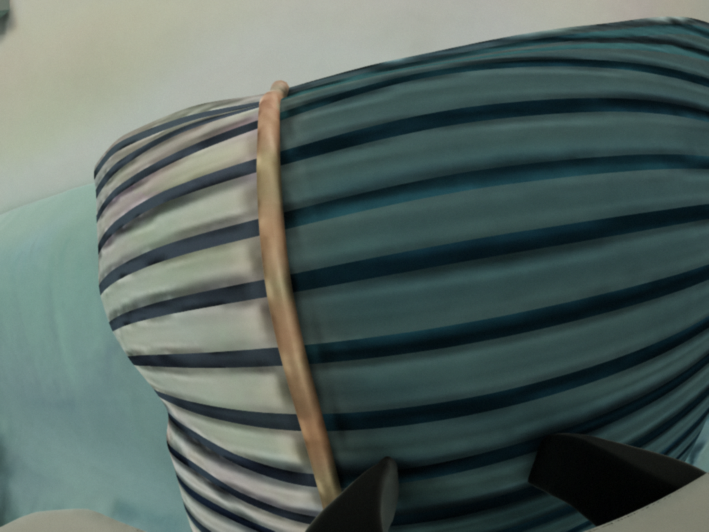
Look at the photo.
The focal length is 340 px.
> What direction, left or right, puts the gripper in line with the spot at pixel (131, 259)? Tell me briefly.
The spot at pixel (131, 259) lies to the gripper's left.
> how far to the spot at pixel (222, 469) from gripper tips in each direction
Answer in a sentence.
Expressed in the hand's own frame, the displacement to the spot at pixel (222, 469) is 117 millimeters to the left, 18 millimeters down and 12 millimeters forward.
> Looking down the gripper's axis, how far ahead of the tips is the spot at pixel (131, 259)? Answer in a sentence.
Along the tool axis, the spot at pixel (131, 259) sits beyond the tool tip by 8 millimeters.
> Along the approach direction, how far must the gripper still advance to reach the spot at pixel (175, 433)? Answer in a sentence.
The spot at pixel (175, 433) lies ahead of the gripper tips, along the gripper axis, by 39 millimeters.
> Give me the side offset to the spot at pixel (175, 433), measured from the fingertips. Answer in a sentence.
Relative to the jaws, the side-to-side position of the spot at pixel (175, 433) is 163 millimeters to the left.
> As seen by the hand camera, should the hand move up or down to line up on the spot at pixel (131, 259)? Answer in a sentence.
Judging by the wrist camera, the tool tip reaches alignment with the spot at pixel (131, 259) by moving up.
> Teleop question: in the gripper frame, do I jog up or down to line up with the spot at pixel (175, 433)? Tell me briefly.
Move down.
